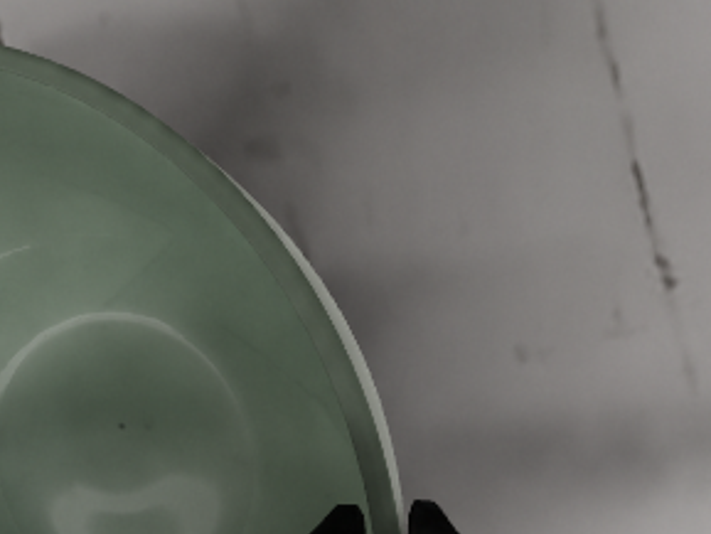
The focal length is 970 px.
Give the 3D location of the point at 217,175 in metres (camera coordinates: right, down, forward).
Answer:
(-0.015, -0.010, 0.110)

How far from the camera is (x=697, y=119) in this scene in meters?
0.183

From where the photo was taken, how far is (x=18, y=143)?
155 mm

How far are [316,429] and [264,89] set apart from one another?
0.081 meters

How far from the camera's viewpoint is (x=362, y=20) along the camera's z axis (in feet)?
0.657

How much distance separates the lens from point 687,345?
7.32 inches

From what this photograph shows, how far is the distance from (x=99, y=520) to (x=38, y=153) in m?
0.068

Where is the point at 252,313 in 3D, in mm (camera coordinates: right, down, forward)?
(-17, 8, 162)

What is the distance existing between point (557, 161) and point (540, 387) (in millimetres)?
45

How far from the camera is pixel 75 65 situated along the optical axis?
0.220m

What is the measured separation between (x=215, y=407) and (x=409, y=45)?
0.083m

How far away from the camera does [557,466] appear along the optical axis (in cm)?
19.5

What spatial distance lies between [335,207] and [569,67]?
55mm

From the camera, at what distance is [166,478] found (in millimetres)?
173

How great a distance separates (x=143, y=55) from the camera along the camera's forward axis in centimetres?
21.5

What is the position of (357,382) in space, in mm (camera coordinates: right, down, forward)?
(0, 13, 107)

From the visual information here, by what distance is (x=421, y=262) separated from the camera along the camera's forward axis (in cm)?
20.0
